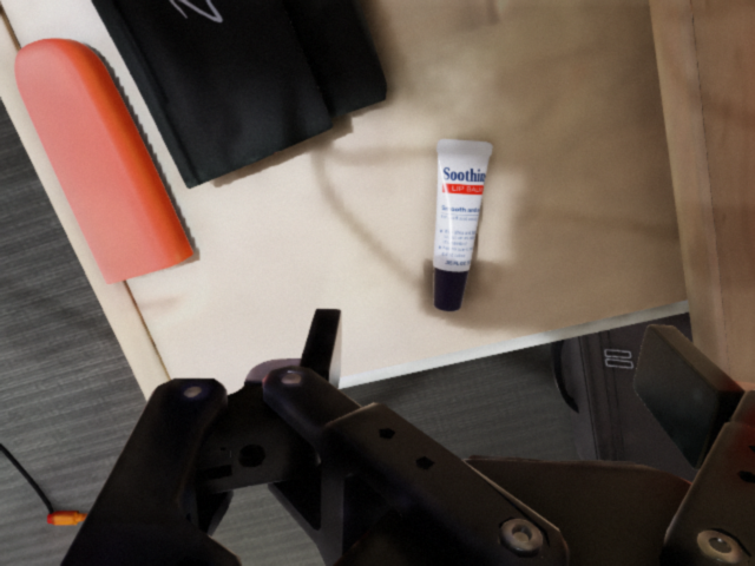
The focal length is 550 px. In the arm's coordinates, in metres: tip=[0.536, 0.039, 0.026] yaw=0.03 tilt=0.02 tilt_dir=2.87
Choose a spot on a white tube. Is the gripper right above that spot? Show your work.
White tube: at (457, 243)
Going straight down, the gripper lands at: (452, 238)
Offset right in the image ~ 0.002 m
Offset up in the image ~ -0.003 m
Image right, in the arm's axes = (cos(yaw), sin(yaw)) = (cos(0.03), sin(0.03)) = (1.000, 0.030)
Image up, in the arm's axes = (-sin(yaw), cos(yaw)) = (-0.030, 1.000)
Move = offset right * image right + offset up * image up = 0.002 * (1.000, 0.030) + (-0.003) * (-0.030, 1.000) = (0.002, -0.003) m
New position = tip + move = (0.536, 0.039) + (0.002, -0.003) = (0.538, 0.036) m
Length of the move = sqrt(0.002**2 + (-0.003)**2) = 0.004 m
Lined up (within 0.02 m)? 0.004 < 0.02, so yes
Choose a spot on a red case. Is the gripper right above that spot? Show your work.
Red case: at (117, 191)
Going straight down, the gripper lands at: (452, 238)
Offset right in the image ~ -0.162 m
Offset up in the image ~ 0.016 m
Image right, in the arm's axes = (cos(yaw), sin(yaw)) = (cos(0.03), sin(0.03)) = (1.000, 0.030)
Image up, in the arm's axes = (-sin(yaw), cos(yaw)) = (-0.030, 1.000)
Move = offset right * image right + offset up * image up = -0.162 * (1.000, 0.030) + 0.016 * (-0.030, 1.000) = (-0.162, 0.011) m
New position = tip + move = (0.536, 0.039) + (-0.162, 0.011) = (0.374, 0.050) m
Length of the move = sqrt((-0.162)**2 + 0.011**2) = 0.162 m
Lined up (within 0.02 m)? 0.162 >= 0.02, so no
